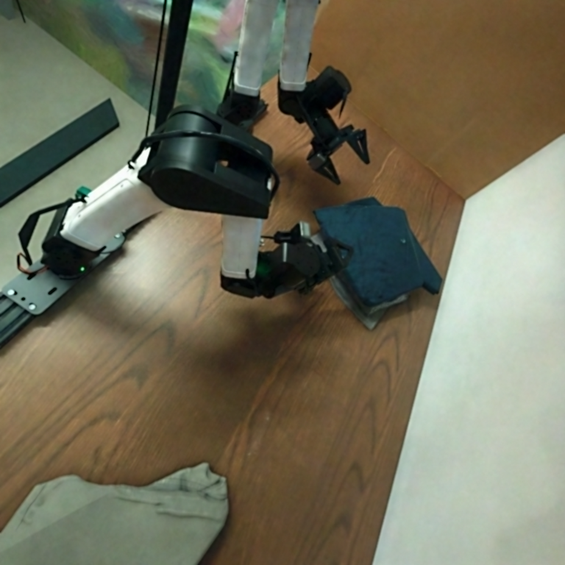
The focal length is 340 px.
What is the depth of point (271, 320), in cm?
73.9
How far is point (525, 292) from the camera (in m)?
0.74
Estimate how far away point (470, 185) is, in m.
1.23
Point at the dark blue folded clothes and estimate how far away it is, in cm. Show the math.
Pixel: (384, 231)
Opposite edges: (351, 200), (403, 294)
Span in the image = √((403 − 351)² + (294 − 200)²) = 107 px
True span ≈ 27.8 cm
Distance from the camera = focal length × true span ÷ span in the image = 340 × 27.8 ÷ 107 = 88.3 cm
